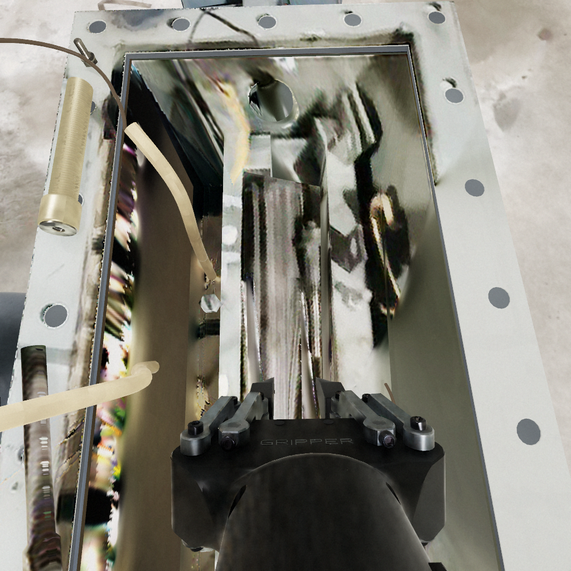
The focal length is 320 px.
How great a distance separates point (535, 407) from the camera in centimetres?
19.4

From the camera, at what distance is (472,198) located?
0.230m

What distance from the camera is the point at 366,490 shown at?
2.82 inches

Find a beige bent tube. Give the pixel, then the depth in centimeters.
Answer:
(47, 402), 15.2 centimeters

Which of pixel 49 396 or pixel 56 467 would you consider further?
pixel 56 467

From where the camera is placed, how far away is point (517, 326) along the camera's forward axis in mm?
207

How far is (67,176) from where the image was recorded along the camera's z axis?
21.1 cm

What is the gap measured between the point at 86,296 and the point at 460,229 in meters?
0.258

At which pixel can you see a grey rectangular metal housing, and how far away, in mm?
(496, 390), 196 mm

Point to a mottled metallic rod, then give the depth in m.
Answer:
(47, 544), 0.162 m

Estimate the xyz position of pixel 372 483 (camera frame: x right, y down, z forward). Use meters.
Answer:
(0.021, 0.048, 0.077)

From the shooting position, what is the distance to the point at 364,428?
0.113 metres

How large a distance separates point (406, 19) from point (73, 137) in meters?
0.285

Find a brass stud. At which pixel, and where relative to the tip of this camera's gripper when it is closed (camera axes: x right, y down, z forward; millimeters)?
(73, 125), offset (-154, -179, -3)

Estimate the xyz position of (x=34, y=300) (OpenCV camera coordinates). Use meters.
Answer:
(-0.164, 0.010, 0.208)

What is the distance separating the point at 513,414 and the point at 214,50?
34.2cm

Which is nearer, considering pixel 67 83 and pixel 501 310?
pixel 501 310

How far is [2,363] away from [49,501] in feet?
1.769

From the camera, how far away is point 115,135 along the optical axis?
0.240 m

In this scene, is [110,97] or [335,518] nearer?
[335,518]

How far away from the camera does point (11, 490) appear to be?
180mm
